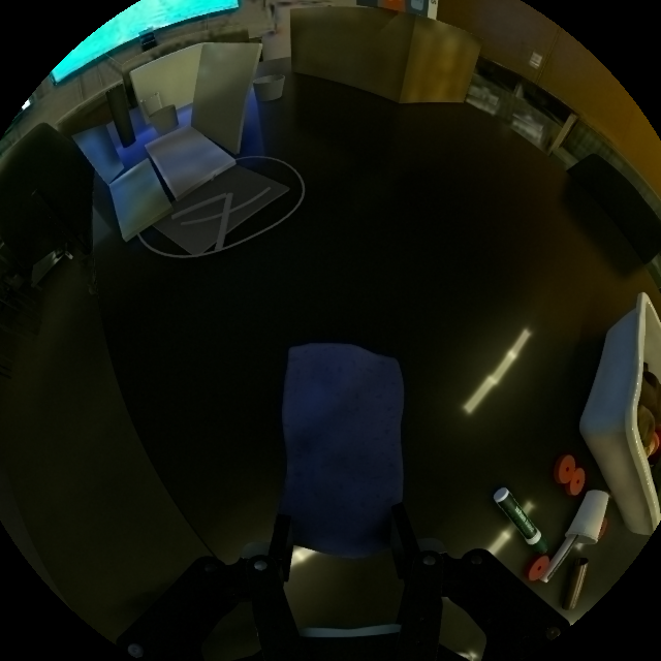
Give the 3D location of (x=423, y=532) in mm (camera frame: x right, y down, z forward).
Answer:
(89, 192, 187)

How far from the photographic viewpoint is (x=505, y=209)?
360 mm

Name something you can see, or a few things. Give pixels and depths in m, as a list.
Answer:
- carton (386,51): 0.401 m
- white plastic bin (627,347): 0.189 m
- upright rectangular panel (216,94): 0.328 m
- chair (584,180): 0.477 m
- cup (167,114): 0.408 m
- tall cylinder (126,127): 0.387 m

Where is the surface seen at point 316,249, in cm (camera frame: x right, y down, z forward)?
(-1.6, -9.5, 29.8)

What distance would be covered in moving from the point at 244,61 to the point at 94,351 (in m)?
1.389

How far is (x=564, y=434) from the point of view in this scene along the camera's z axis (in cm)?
22.0

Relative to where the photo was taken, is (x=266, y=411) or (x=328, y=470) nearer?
(x=328, y=470)

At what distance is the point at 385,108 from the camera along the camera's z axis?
1.625ft

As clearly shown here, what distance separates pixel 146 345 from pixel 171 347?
0.038 m

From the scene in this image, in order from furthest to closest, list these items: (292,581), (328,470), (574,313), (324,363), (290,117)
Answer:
1. (290,117)
2. (574,313)
3. (292,581)
4. (324,363)
5. (328,470)

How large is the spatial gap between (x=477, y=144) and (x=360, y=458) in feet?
2.345

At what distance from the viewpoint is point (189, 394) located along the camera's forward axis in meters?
0.229

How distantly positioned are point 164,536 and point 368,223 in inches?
50.01

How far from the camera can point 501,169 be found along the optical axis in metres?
0.420

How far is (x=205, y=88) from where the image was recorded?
340 millimetres

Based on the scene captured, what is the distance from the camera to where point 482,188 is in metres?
0.377

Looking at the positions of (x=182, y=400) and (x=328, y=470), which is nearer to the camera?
(x=328, y=470)

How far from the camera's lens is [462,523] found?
0.189 m
